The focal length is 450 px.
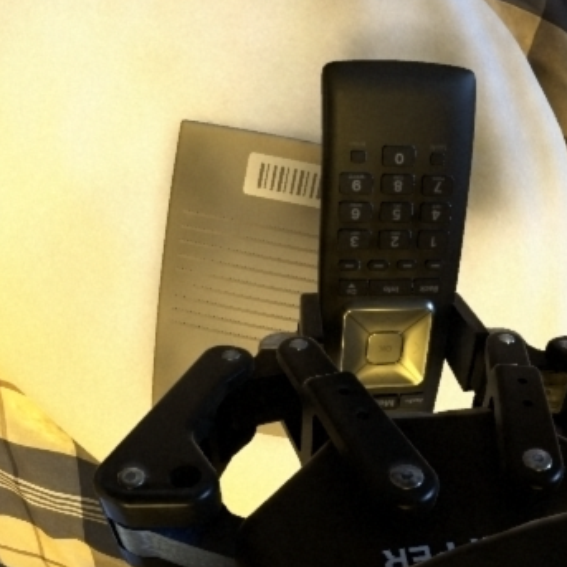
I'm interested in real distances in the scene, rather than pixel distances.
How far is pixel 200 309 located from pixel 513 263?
17.7 centimetres

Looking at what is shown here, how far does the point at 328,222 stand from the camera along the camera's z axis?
0.142 m

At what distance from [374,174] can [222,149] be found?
10.0 cm

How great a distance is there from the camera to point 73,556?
469 mm

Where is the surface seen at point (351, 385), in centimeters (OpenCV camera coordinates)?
(1.5, 2.2, 9.6)

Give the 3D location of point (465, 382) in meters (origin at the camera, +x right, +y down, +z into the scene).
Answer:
(0.059, 0.033, 0.137)

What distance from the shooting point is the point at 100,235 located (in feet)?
0.758

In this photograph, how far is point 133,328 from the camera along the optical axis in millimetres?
252

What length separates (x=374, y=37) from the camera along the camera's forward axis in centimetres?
19.3

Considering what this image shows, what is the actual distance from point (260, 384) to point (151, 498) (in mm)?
50

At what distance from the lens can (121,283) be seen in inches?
9.48

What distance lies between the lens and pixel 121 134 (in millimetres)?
213

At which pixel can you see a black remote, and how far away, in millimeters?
(381, 328), 154 millimeters

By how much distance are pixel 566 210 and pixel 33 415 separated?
0.462 metres

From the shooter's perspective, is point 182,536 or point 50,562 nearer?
point 182,536

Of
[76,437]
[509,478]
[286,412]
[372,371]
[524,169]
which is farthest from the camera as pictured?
[76,437]

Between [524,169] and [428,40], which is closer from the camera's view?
[428,40]

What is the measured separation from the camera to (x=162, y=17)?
0.190 metres
